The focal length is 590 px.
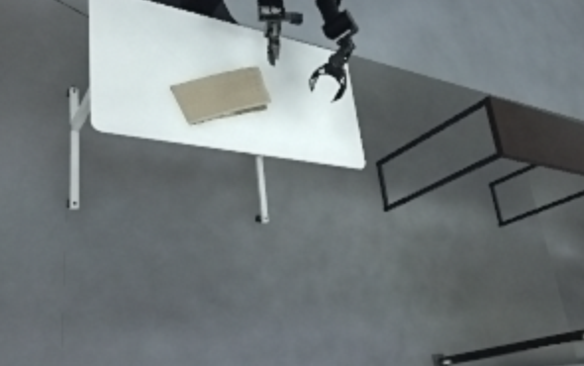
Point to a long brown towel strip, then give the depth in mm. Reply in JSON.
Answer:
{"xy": [226, 99], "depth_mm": 2302}

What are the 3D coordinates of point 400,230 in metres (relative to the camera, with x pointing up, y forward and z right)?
(-0.303, 3.732, 0.689)

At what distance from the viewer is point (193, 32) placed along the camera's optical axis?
2370mm

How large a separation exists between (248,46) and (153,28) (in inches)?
16.48

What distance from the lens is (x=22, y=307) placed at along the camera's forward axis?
2372mm

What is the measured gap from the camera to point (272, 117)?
7.959 ft

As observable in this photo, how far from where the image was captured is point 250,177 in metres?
3.25

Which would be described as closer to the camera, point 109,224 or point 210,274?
point 109,224

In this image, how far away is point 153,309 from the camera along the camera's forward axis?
2.67 meters

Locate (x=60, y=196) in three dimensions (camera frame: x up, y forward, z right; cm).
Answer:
(-6.3, 263.1, -104.0)

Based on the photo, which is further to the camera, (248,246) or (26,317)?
(248,246)

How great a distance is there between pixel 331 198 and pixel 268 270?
26.35 inches

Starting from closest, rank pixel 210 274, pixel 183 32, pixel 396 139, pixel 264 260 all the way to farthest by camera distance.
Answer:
pixel 183 32 < pixel 210 274 < pixel 264 260 < pixel 396 139

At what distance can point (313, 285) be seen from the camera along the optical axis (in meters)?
3.20

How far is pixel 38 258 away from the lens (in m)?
2.48

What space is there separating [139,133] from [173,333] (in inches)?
41.65

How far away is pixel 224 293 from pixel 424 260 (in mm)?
1459

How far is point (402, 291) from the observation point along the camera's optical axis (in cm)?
354.5
